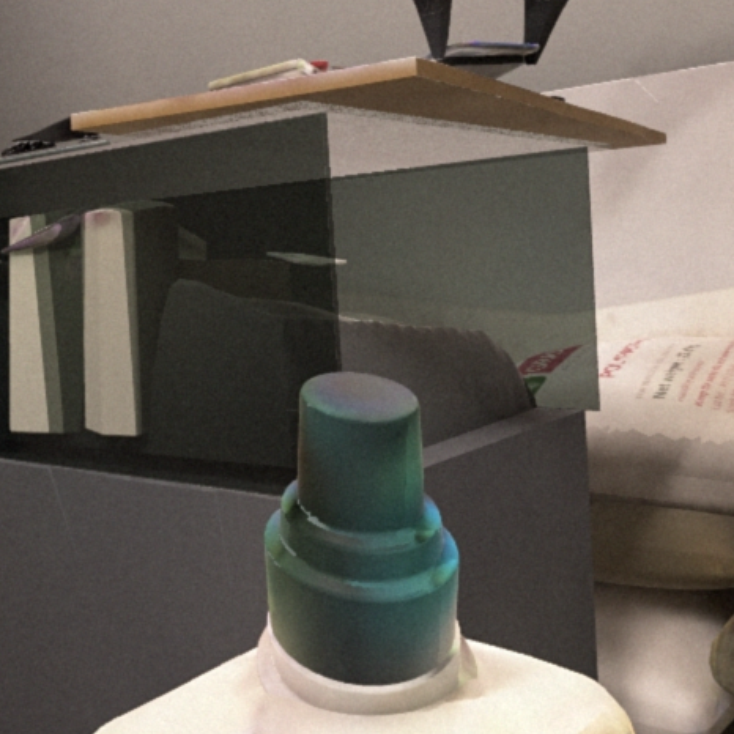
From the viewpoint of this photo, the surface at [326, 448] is 11cm away.
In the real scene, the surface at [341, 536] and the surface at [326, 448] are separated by 1cm, point to point.
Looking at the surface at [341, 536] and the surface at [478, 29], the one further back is the surface at [478, 29].
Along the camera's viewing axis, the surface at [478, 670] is 14cm out.
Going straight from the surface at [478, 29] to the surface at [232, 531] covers 160cm.
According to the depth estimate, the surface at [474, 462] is 94cm from the camera.
